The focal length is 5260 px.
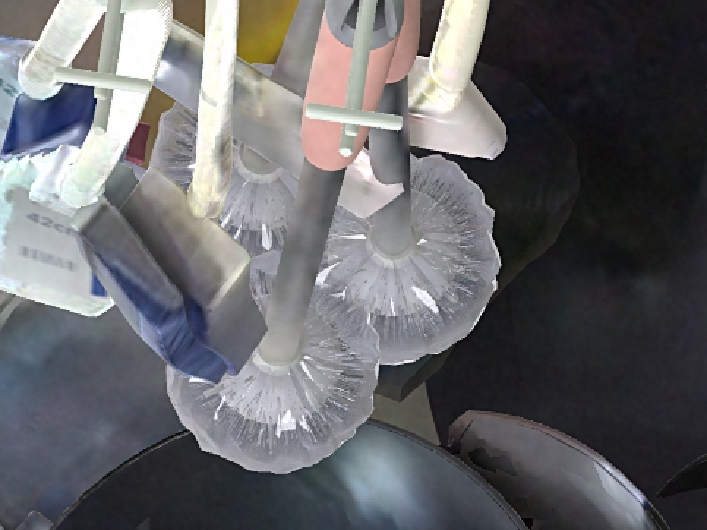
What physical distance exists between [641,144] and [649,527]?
0.953 ft

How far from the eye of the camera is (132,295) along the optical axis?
2002 mm

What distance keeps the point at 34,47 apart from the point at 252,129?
11.8 centimetres

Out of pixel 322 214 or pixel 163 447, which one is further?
pixel 163 447

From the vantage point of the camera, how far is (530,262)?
2.49 m

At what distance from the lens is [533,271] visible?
8.171 feet

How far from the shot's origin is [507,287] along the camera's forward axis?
2.50 m

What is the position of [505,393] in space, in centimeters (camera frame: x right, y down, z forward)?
(7.2, 6.0, 248.4)

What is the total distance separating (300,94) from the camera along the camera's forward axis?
2.02 metres

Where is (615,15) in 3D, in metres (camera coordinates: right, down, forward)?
(0.121, -0.115, 2.436)

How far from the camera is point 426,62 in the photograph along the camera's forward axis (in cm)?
203.3

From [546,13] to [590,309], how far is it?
0.14 meters

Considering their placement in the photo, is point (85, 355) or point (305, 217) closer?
point (305, 217)

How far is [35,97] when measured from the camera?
6.682 ft

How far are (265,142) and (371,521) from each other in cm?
33.5

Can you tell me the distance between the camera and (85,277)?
208.6cm

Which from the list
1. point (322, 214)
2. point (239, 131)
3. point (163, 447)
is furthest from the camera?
point (163, 447)
